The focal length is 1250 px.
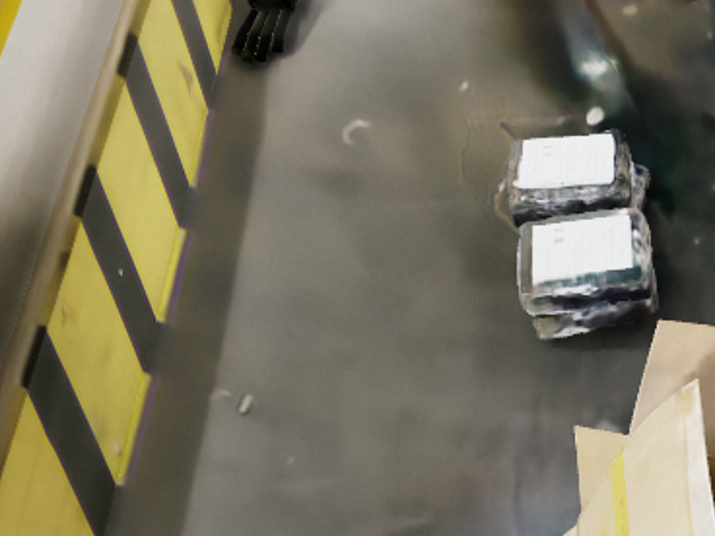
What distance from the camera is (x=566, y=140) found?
189.6cm

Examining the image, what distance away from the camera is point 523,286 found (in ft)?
5.74

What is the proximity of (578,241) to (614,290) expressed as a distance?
9.5 cm

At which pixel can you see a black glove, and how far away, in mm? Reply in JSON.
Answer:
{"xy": [271, 0], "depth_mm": 2479}

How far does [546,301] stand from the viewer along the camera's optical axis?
69.09 inches

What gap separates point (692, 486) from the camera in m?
1.14

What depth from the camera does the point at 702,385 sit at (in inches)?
51.66

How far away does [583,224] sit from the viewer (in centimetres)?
178.0

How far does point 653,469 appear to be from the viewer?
47.85 inches

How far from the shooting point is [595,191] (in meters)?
1.82

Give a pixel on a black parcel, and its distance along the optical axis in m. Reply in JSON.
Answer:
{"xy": [607, 263], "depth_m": 1.729}

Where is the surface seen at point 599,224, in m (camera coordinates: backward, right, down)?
(-1.772, 0.348, -0.063)

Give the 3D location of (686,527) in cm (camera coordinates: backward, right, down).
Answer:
(-112.9, 30.4, 24.0)
